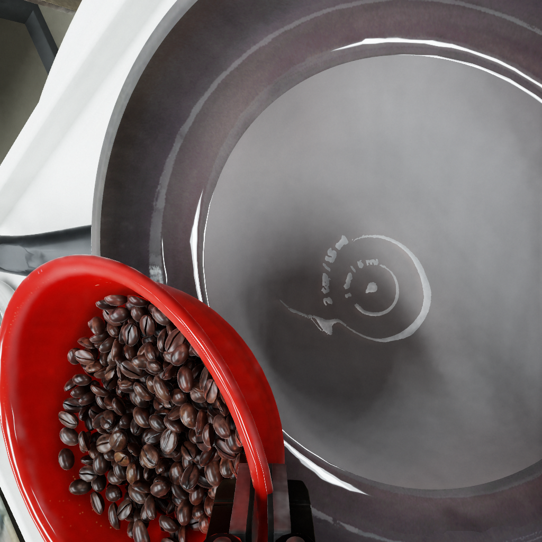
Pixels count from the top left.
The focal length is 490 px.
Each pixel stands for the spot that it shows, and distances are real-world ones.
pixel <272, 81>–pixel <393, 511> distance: 10 inches
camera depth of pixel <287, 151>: 11 inches
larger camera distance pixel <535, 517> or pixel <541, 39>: Pixel <535, 517>
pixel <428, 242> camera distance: 9 inches
